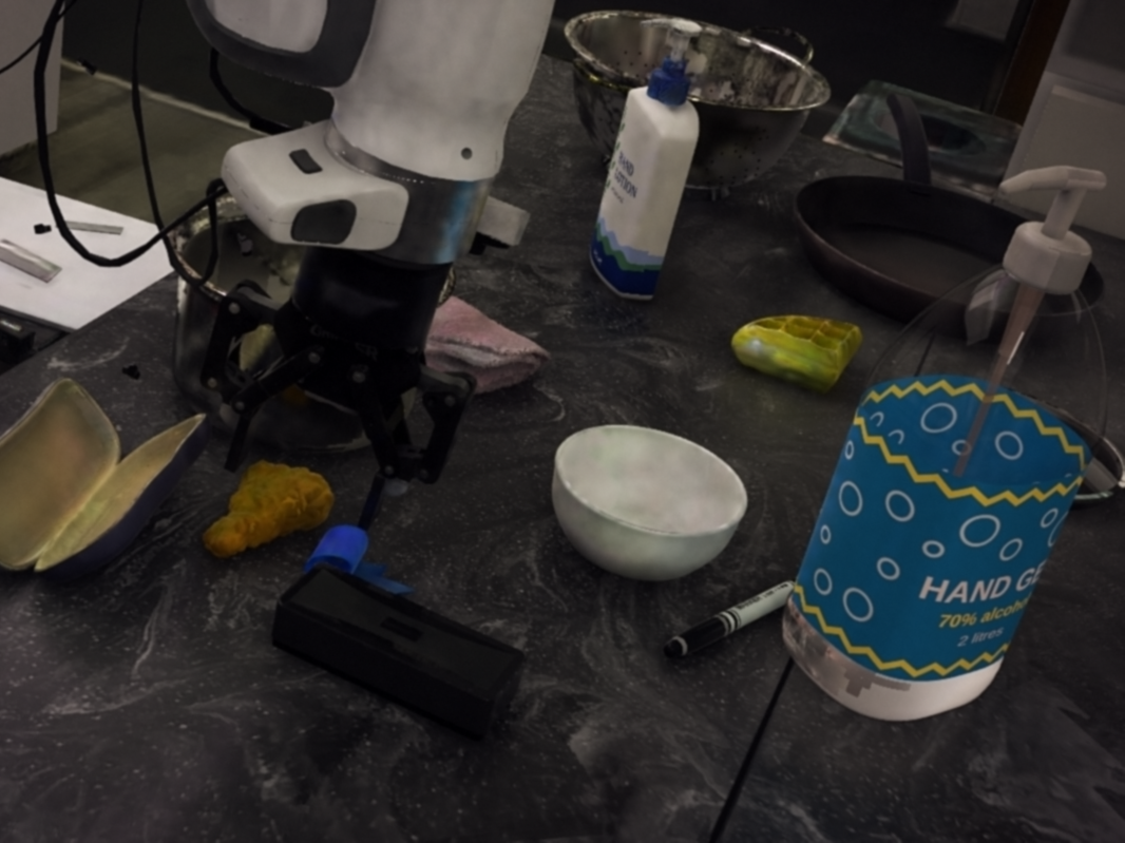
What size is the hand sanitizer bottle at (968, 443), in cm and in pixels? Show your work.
Real span ≈ 24.2 cm
Edges: (849, 710), (1038, 288)
Apparent span = sqrt((1038 - 849)^2 + (710 - 288)^2) = 462 px
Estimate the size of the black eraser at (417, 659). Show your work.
Real span ≈ 12.7 cm
Edges: (279, 596), (510, 701)
Apparent span = sqrt((510 - 279)^2 + (701 - 596)^2) = 254 px
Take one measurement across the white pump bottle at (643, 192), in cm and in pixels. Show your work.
Real span ≈ 21.4 cm
Edges: (620, 297), (682, 19)
Apparent span = sqrt((682 - 620)^2 + (297 - 19)^2) = 285 px
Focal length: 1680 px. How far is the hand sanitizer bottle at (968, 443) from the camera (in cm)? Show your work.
Depth = focal length * real span / apparent span = 1680 * 24.2 / 462 = 88.0 cm
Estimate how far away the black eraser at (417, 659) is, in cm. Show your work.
Depth = focal length * real span / apparent span = 1680 * 12.7 / 254 = 84.0 cm
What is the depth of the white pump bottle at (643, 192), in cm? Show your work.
Depth = focal length * real span / apparent span = 1680 * 21.4 / 285 = 126.1 cm
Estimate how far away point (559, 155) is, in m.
1.558
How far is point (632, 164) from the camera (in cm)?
127.4
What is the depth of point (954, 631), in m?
0.863
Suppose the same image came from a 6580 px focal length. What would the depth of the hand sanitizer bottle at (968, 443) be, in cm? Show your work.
Depth = focal length * real span / apparent span = 6580 * 24.2 / 462 = 344.7 cm
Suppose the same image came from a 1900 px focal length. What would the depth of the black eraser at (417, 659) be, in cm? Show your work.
Depth = focal length * real span / apparent span = 1900 * 12.7 / 254 = 95.0 cm
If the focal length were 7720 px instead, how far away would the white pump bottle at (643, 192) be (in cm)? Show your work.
Depth = focal length * real span / apparent span = 7720 * 21.4 / 285 = 579.7 cm
